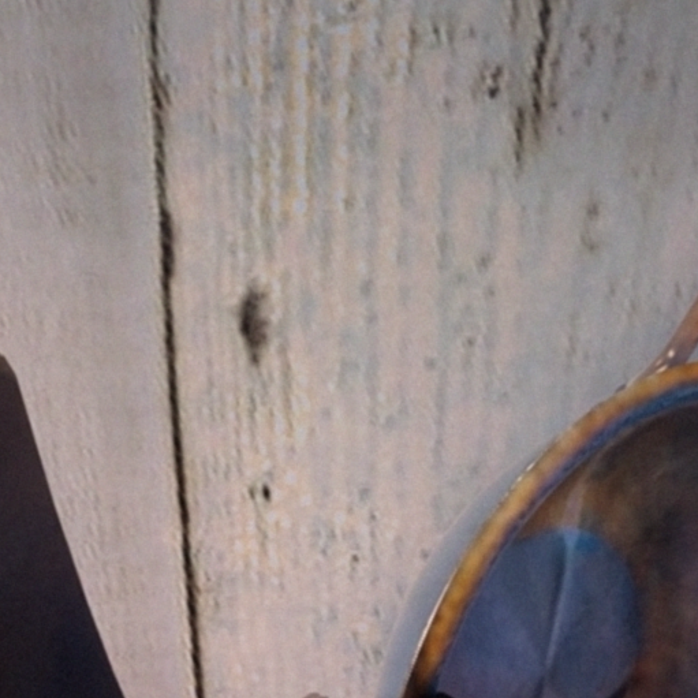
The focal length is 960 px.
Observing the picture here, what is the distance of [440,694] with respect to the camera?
0.116 meters

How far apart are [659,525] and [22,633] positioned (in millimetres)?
146

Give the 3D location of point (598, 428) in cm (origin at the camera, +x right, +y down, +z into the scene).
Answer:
(2.8, 0.9, 10.6)

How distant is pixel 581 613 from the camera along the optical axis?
0.485ft

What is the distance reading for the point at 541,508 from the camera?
0.141m

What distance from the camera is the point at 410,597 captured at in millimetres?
114

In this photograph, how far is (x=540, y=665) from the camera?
0.473ft

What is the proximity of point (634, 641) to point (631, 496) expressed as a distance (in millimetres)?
26

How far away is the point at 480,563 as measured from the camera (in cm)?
9.9

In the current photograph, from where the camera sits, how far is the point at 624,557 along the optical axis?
15.2cm

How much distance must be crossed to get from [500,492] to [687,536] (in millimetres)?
57

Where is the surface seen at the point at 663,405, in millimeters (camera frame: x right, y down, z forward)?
(36, 7, 111)

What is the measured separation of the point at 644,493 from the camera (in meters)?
0.148

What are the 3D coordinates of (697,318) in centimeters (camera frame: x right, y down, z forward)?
(4.2, -0.4, 11.6)

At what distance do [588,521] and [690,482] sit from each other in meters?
0.017

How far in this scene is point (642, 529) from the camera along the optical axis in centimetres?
15.2

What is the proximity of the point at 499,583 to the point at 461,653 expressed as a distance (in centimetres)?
1.1
